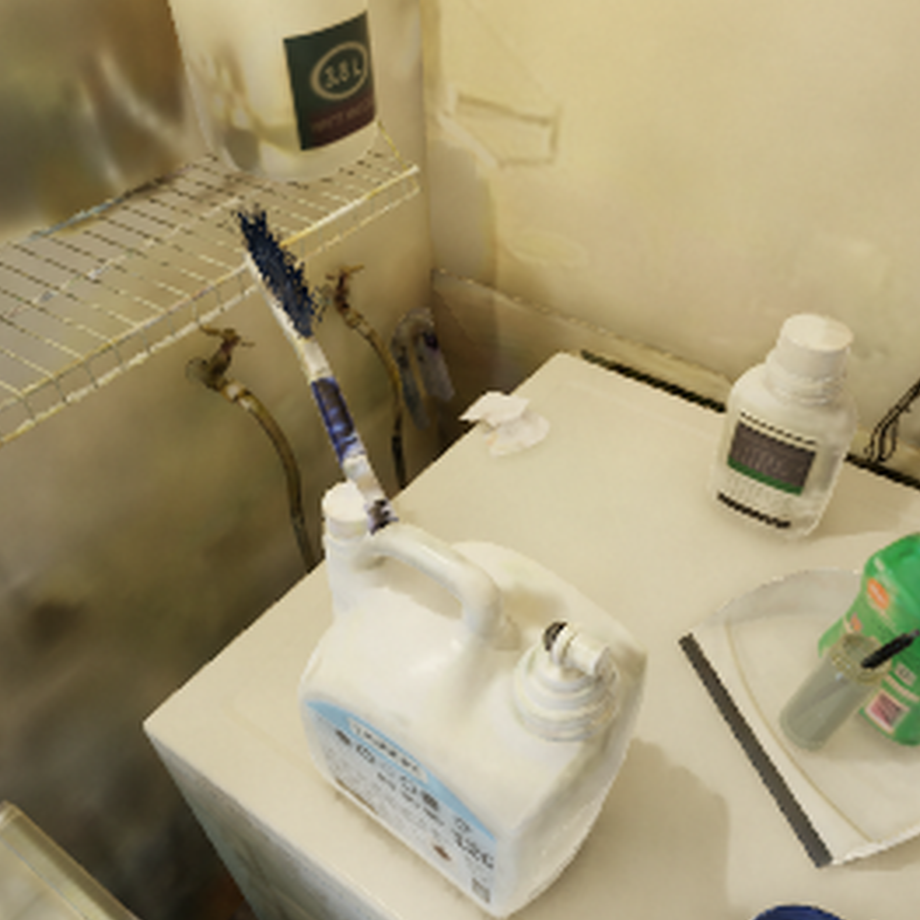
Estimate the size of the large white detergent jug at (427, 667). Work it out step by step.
True size ≈ 22.7 cm
Edges: (332, 591), (601, 805)
Apparent size = sqrt((601 - 332)^2 + (805 - 591)^2) = 344 px
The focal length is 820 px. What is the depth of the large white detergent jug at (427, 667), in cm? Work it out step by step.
Distance = focal length * true size / apparent size = 820 * 22.7 / 344 = 54.1 cm
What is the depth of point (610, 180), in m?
1.033
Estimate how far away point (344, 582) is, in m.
0.557
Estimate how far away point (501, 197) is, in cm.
114.1
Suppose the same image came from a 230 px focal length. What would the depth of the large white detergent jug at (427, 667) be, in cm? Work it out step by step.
Distance = focal length * true size / apparent size = 230 * 22.7 / 344 = 15.2 cm
